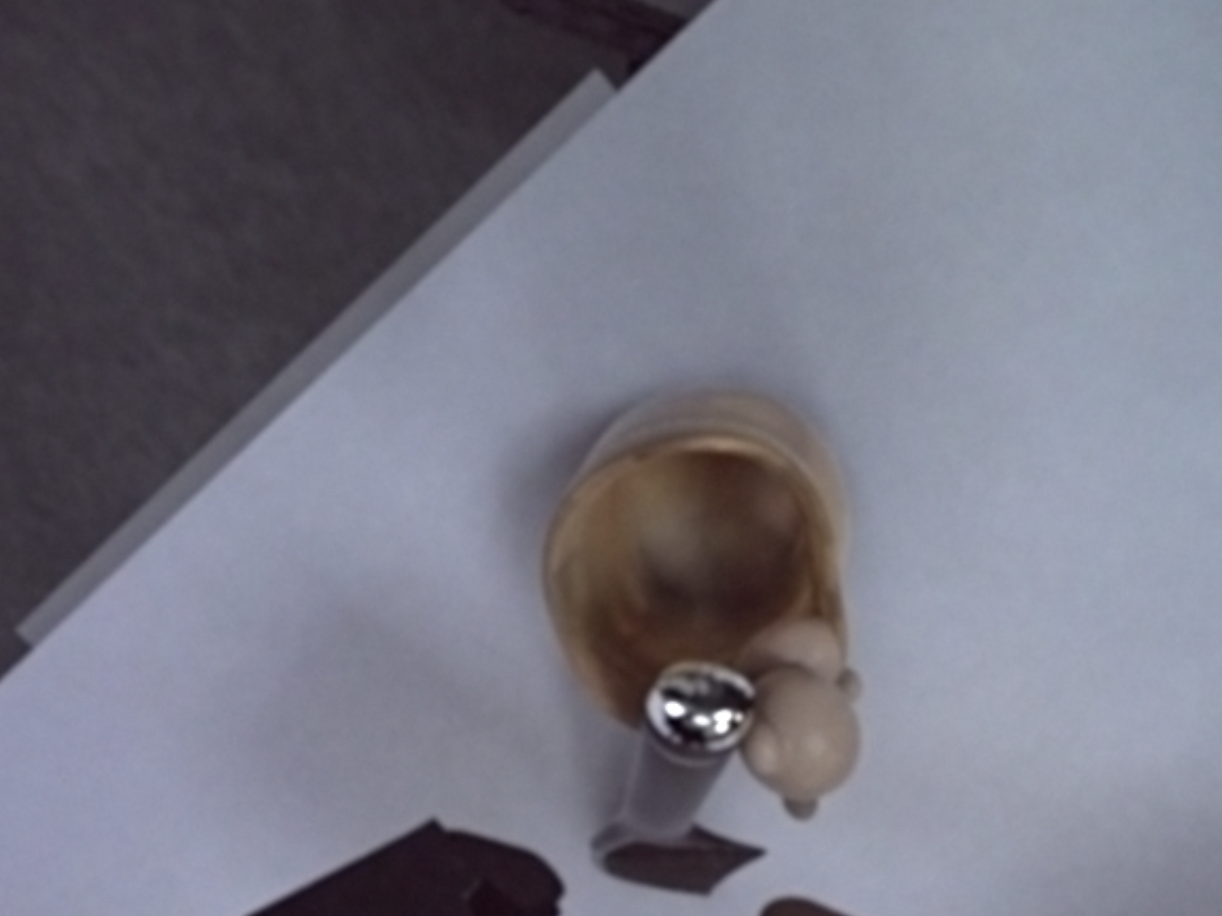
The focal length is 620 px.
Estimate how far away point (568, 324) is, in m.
0.197
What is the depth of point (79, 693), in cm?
26.6
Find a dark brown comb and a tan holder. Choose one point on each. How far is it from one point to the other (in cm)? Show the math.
Dark brown comb: at (662, 810), depth: about 15.0 cm
Tan holder: at (647, 581), depth: about 21.0 cm
Difference across the image: about 4.4 cm
Depth difference = 21.0 - 15.0 = 6.0 cm
Distance = sqrt(difference across the image^2 + depth difference^2) = sqrt(4.4^2 + 6.0^2) = 7.4 cm
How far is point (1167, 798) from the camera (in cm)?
22.8
